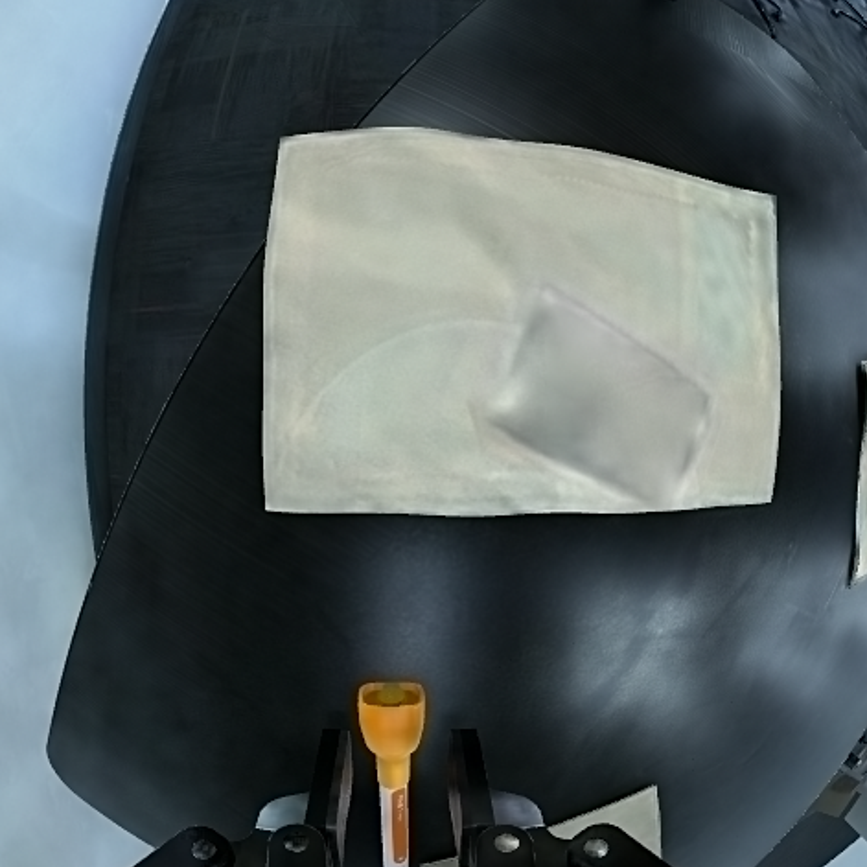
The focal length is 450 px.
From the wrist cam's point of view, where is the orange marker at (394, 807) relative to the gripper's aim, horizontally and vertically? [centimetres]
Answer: 0.2 centimeters to the left; 3.5 centimeters down
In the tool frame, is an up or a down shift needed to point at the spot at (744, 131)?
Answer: up
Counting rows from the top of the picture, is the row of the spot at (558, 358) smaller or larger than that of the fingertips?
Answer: smaller
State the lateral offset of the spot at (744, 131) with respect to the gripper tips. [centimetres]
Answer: 13.2 centimeters to the right
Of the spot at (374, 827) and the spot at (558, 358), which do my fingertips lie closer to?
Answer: the spot at (374, 827)
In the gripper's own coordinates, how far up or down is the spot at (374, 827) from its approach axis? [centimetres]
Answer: 6.5 centimeters down
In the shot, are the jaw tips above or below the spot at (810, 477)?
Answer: below
